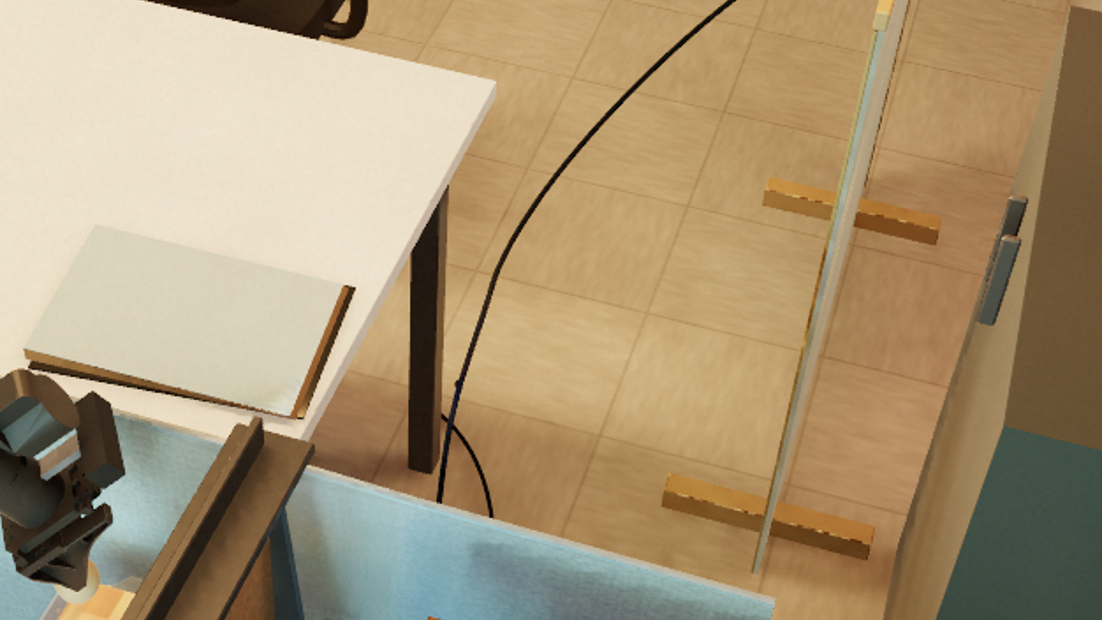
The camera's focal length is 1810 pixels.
How long is the flat rectangular slab at its longest point in feet? approx. 1.0 ft
